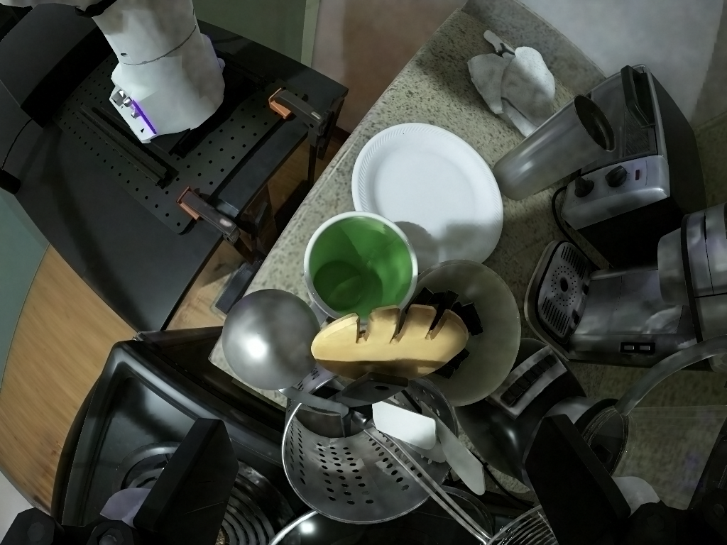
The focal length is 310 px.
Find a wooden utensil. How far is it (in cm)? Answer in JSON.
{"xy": [428, 354], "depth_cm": 12.9}
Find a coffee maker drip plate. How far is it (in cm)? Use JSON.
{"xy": [572, 277], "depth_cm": 42.5}
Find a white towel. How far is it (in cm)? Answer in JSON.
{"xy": [521, 89], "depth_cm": 45.8}
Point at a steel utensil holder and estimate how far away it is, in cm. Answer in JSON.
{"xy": [387, 487], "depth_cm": 21.5}
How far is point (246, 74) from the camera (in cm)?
41.8
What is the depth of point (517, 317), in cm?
32.6
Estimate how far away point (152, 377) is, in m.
0.255
